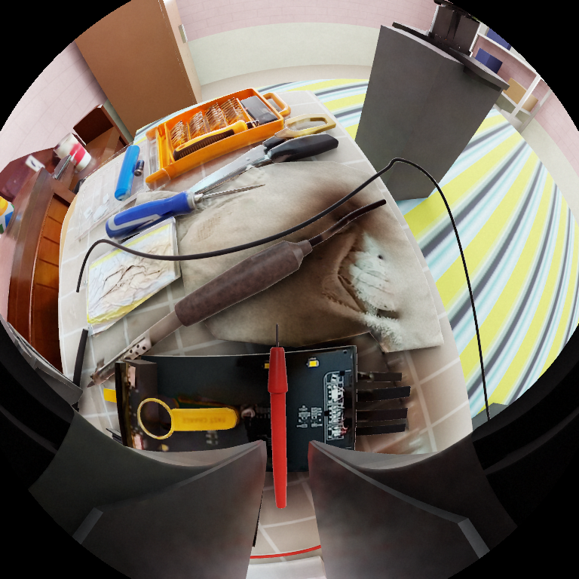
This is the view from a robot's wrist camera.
From the viewpoint of this photo, the scissors located at column 308, row 138 is 166 mm away.
Looking through the camera, the blue screwdriver located at column 124, row 220 is about 139 mm away.
The actual distance between the red test probe located at column 275, row 374 and point column 98, row 290 is close to 155 mm.
As the crow flies, the blue screwdriver located at column 124, row 220 to the scissors located at column 308, row 138 is 166 mm.
